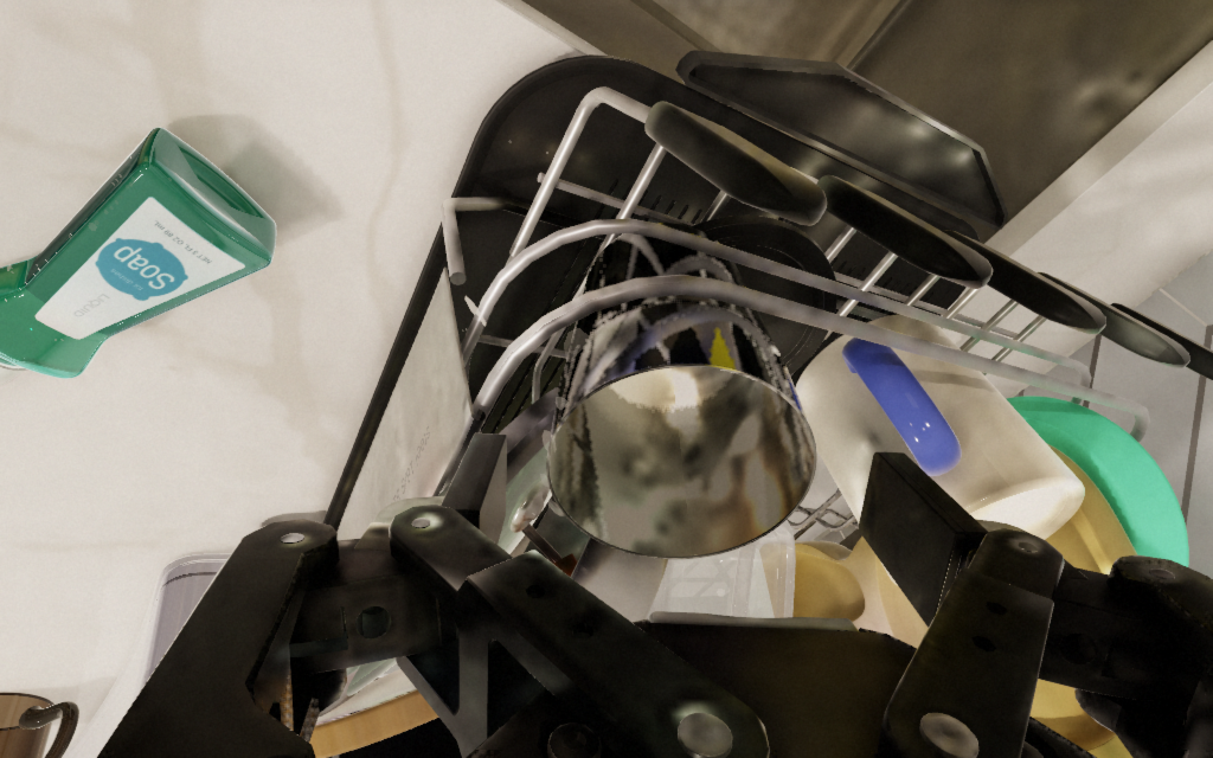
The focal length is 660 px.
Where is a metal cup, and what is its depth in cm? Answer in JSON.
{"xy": [720, 404], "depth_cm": 22.4}
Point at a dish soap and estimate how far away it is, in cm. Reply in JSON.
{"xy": [151, 206], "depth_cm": 21.3}
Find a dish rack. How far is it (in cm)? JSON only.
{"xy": [391, 470], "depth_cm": 23.5}
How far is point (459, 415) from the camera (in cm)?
18.2
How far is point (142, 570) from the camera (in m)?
0.403
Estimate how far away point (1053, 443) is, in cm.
31.0
